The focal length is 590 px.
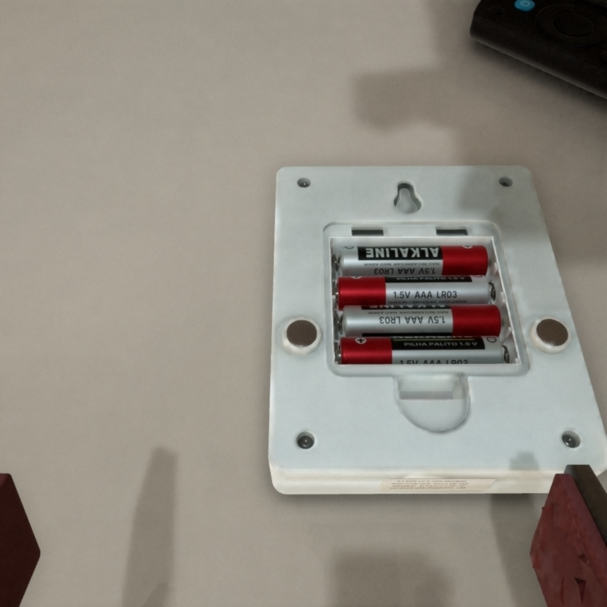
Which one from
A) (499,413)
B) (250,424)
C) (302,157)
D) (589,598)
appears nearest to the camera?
(589,598)

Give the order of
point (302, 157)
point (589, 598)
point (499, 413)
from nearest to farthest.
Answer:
point (589, 598) < point (499, 413) < point (302, 157)

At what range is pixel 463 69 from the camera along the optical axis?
26.0 centimetres

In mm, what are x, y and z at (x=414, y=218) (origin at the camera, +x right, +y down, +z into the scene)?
(34, -26, 177)

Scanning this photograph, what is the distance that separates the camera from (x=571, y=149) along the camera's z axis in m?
0.233

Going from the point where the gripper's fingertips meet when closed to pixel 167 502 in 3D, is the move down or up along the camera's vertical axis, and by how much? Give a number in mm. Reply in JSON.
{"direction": "down", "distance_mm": 19}

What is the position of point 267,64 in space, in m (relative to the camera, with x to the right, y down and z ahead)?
(-0.016, -0.106, 0.262)

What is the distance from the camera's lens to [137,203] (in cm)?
21.8

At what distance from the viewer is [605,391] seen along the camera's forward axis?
0.178 m

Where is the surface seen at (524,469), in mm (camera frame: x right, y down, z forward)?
(51, 39, 137)

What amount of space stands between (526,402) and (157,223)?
138 millimetres

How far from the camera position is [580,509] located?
0.285 feet

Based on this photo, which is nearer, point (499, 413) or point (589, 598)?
point (589, 598)

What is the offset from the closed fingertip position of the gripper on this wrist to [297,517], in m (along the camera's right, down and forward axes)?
(0.002, 0.022, 0.059)

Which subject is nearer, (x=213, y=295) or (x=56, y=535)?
(x=56, y=535)

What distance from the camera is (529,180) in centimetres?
18.6

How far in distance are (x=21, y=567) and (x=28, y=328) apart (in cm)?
10.8

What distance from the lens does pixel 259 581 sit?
15.0 centimetres

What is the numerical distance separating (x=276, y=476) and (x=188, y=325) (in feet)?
0.220

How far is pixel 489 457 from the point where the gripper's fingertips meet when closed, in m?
0.062

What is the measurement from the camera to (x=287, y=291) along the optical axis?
163 millimetres

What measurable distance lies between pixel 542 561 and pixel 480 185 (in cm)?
11.9

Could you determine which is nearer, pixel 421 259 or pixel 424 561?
pixel 424 561

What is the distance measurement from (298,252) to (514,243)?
63 millimetres

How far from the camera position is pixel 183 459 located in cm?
16.7

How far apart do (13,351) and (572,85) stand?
0.244 metres

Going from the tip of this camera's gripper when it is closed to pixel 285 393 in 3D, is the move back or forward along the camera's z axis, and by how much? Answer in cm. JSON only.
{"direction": "forward", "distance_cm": 4.8}
